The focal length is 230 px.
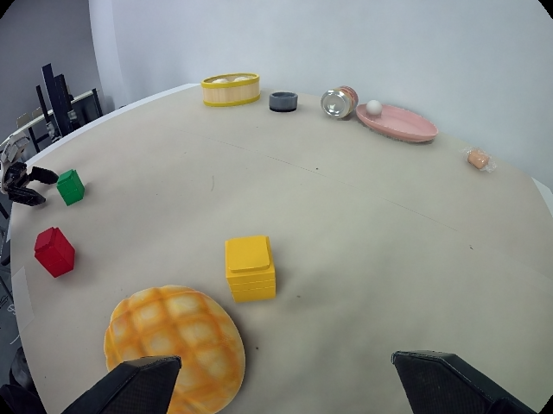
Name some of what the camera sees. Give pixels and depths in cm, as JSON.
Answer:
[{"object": "yellow rimmed round basket", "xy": [218, 97], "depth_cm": 52.5}, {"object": "drink can", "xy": [338, 101], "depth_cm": 43.8}, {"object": "green block", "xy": [66, 184], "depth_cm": 23.7}, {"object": "yellow block", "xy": [251, 258], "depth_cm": 14.6}, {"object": "pink plate", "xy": [405, 127], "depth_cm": 44.8}, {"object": "red block", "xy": [58, 245], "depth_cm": 15.8}]

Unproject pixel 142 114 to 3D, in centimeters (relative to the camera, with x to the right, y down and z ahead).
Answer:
(-40.0, -27.6, 56.7)

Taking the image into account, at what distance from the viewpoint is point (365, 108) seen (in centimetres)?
49.4

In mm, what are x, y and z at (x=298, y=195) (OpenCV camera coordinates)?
(25, -13, 264)

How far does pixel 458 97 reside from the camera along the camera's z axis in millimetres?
389

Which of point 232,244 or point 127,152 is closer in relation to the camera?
point 232,244

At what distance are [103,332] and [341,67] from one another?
0.706m

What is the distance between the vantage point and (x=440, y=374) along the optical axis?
0.137 feet

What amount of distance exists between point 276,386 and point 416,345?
0.350 feet

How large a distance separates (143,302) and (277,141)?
31.7 centimetres

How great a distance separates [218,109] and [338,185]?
0.400 m

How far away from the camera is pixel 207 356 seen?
105 millimetres

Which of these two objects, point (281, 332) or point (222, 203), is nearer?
point (281, 332)

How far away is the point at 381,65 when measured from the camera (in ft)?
1.534

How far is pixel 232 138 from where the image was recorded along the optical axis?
38.6 cm

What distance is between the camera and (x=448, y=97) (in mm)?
408

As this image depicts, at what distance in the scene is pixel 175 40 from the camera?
786 millimetres

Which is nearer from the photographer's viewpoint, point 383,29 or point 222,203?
point 222,203
